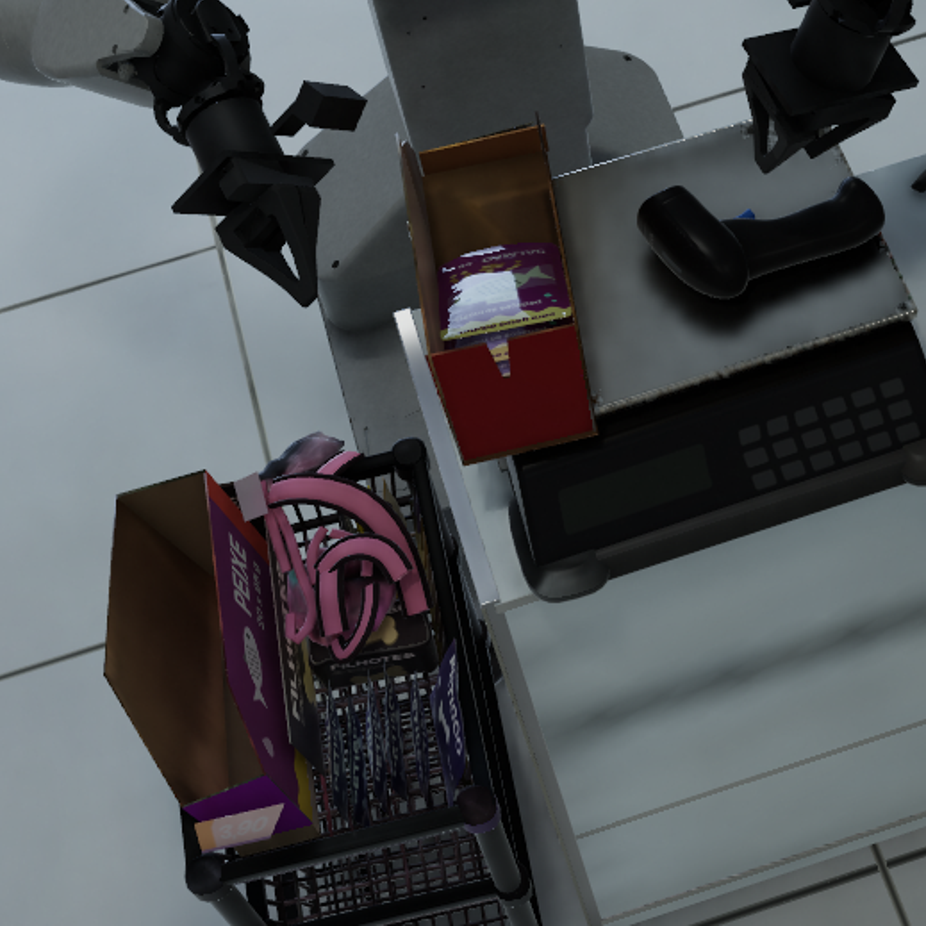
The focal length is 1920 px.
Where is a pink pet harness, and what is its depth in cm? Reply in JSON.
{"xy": [375, 564], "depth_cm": 181.3}
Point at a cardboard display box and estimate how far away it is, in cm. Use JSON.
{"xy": [470, 179], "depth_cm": 155.0}
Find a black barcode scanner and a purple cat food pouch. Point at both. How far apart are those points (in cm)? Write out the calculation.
Black barcode scanner: at (803, 238), depth ~ 143.7 cm
Purple cat food pouch: at (493, 295), depth ~ 141.4 cm
Difference across the image ~ 23.6 cm
Depth difference = 143.7 - 141.4 = 2.3 cm
Distance = sqrt(difference across the image**2 + depth difference**2) = sqrt(23.6**2 + 2.3**2) = 23.7 cm
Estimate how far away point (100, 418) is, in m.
2.65
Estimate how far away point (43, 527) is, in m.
2.56
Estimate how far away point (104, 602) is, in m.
2.48
